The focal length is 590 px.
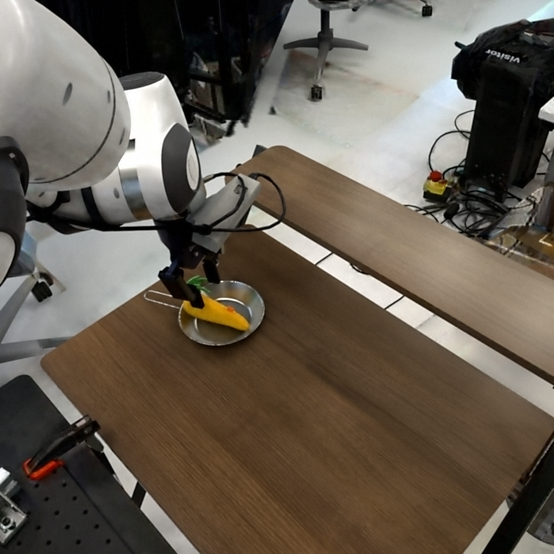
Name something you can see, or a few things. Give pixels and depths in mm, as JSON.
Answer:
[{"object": "yellow toy", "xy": [228, 317], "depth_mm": 915}]

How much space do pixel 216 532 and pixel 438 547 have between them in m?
0.263

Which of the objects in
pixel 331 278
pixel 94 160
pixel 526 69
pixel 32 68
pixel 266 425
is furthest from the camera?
pixel 526 69

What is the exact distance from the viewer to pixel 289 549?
697 millimetres

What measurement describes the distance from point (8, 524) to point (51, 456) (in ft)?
0.299

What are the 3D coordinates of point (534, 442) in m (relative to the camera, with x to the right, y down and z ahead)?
(0.336, 0.215, 0.770)

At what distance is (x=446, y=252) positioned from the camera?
84.8cm

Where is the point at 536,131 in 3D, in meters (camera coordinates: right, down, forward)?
(0.910, -0.510, 2.074)

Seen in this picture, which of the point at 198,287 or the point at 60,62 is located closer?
the point at 60,62

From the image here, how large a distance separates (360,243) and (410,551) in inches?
16.35

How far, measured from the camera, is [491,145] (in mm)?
2073

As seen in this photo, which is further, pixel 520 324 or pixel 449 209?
pixel 449 209

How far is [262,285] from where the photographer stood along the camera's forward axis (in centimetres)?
100.5

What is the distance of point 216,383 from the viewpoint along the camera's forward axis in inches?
34.25

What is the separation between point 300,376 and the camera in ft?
2.849

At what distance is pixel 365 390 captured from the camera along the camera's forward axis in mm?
844

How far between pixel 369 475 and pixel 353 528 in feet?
0.232

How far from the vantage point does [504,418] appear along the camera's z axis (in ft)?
2.616
